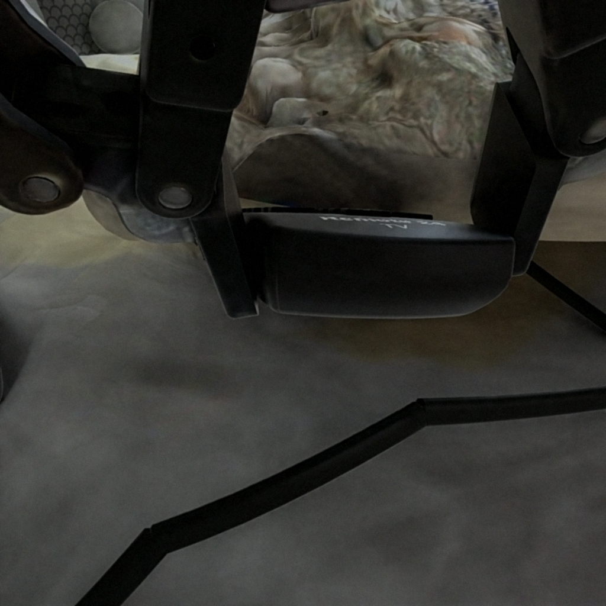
Pixel 17,297 and pixel 296,313: which of them is farther from the lens? Format: JSON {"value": "pixel 17,297"}
Give me the range from the camera to pixel 482,432. Report lengths in cm. Format: JSON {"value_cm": 17.5}
Find the distance between pixel 20,161 and pixel 482,432. Report lengths in cm. Format: JSON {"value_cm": 13.9}
How far into the scene is pixel 533,202, counting from the camera? Report lengths in cm. Format: JSON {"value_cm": 11.2}
